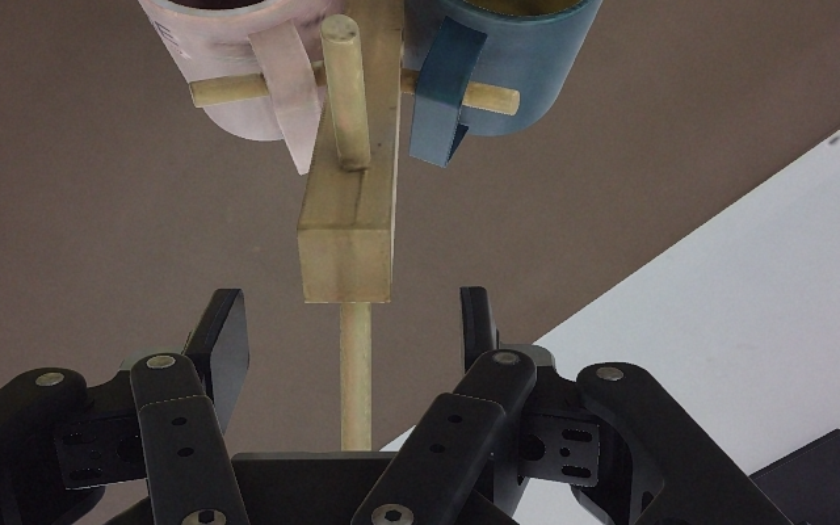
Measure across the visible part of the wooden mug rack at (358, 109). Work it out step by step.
Real span ~ 2.6 cm
Edges: (298, 219), (394, 227)
Span in pixels = sqrt((394 - 298)**2 + (227 - 219)**2) = 96 px
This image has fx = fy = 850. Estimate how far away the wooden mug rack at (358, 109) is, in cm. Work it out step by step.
Distance = focal length * real span / span in pixels = 850 * 2.6 / 96 = 23.0 cm
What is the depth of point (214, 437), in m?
0.134
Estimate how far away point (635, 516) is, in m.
0.145
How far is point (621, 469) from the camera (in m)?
0.164
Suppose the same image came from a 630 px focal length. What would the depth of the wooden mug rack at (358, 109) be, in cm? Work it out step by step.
Distance = focal length * real span / span in pixels = 630 * 2.6 / 96 = 17.1 cm
